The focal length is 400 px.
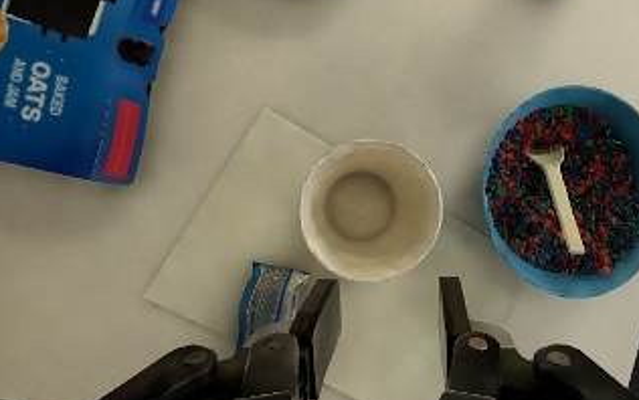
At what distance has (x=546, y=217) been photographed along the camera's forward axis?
1.057ft

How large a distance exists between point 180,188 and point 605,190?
1.201ft

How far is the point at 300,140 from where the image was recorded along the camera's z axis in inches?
13.97

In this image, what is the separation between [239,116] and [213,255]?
0.386ft

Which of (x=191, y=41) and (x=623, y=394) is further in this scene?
(x=191, y=41)

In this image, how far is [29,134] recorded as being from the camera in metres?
0.326

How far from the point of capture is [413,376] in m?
0.353

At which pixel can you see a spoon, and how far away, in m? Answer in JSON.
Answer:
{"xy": [551, 164], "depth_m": 0.293}

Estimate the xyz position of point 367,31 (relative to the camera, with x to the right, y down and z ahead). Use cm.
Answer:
(5.1, -15.2, 35.4)

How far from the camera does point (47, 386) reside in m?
0.371

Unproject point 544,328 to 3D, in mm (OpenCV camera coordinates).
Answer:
(227, 128, 348)

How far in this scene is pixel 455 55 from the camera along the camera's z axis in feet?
1.146

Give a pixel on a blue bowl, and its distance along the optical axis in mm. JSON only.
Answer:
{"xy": [599, 102], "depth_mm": 286}

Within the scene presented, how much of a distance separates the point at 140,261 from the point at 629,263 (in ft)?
1.335

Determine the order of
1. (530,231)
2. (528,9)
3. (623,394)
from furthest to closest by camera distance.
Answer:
(528,9) > (530,231) > (623,394)

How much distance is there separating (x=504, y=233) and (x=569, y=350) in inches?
10.00

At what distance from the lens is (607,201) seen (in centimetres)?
30.1

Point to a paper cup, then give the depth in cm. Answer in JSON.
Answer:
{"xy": [360, 194], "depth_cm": 34.7}

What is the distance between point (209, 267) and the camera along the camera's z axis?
0.361m

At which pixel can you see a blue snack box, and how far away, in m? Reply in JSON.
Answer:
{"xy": [35, 51], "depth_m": 0.323}

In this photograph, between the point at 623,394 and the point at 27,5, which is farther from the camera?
the point at 27,5
